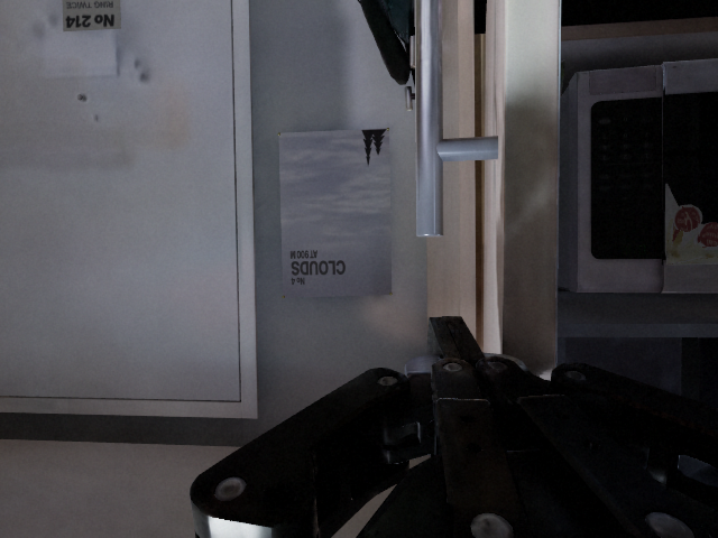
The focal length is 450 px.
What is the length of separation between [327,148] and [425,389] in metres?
1.183

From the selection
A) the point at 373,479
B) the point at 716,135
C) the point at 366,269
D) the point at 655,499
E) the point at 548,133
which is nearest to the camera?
the point at 655,499

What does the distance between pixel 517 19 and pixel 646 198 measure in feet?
1.661

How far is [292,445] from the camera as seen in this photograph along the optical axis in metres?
0.090

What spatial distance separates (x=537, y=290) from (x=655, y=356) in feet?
2.237

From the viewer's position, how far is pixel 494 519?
0.214 feet

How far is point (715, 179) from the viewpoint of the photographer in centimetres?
53.4

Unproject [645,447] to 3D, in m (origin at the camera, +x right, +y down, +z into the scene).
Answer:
(0.069, 0.043, 0.108)

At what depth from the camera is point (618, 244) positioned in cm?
55.7

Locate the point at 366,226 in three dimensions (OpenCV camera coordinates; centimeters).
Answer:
(2.0, -11.6, 123.6)

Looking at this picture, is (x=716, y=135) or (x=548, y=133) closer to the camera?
(x=548, y=133)

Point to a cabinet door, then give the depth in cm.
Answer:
(531, 333), 14.4 cm

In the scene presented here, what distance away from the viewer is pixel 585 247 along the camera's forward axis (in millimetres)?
565

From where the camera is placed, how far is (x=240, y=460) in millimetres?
86

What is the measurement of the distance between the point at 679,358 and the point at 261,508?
793 mm

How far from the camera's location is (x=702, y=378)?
669 mm

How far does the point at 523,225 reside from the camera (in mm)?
144

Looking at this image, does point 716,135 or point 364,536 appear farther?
point 716,135
